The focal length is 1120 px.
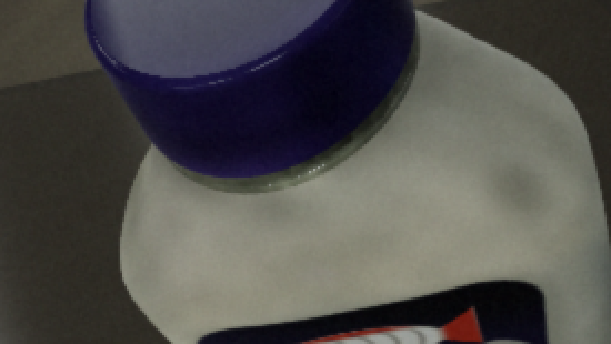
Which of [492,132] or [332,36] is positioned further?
[492,132]

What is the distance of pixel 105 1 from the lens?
0.14m

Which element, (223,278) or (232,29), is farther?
(223,278)

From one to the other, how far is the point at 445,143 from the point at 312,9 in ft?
0.10

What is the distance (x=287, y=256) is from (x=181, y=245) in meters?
0.02

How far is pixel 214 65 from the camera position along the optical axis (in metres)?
0.13

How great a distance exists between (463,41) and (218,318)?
0.05 metres

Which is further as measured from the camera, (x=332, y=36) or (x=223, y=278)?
(x=223, y=278)

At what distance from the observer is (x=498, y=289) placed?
162 millimetres

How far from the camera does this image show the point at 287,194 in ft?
0.48

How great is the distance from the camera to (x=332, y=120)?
135 mm

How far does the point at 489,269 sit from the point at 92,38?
6.3 cm

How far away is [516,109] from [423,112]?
1.8 cm

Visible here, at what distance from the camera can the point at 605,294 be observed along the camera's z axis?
0.18m

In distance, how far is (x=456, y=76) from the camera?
15.4cm

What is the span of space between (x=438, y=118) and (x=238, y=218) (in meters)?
0.03

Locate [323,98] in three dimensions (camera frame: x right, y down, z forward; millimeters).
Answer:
(2, -9, 132)

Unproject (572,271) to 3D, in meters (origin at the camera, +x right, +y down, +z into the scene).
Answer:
(0.039, 0.015, 0.166)

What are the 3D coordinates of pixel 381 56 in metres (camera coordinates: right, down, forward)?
(0.009, -0.014, 0.136)

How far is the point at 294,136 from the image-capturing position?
134 mm

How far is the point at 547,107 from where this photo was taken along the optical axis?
163 mm
